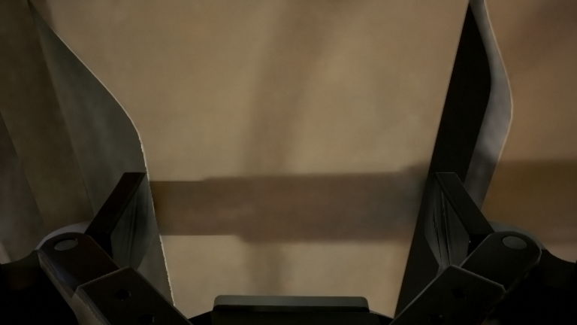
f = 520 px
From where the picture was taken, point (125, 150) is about 19.6 centimeters away.
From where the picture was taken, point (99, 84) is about 16.6 centimeters away.
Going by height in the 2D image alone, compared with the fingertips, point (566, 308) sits lower.
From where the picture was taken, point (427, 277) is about 34.2 centimeters away.
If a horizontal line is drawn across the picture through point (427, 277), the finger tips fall above it.
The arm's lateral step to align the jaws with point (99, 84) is 6.1 centimeters to the left.
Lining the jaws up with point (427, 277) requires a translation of 9.1 centimeters to the right and 13.1 centimeters down.
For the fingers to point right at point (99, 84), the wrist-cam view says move up.
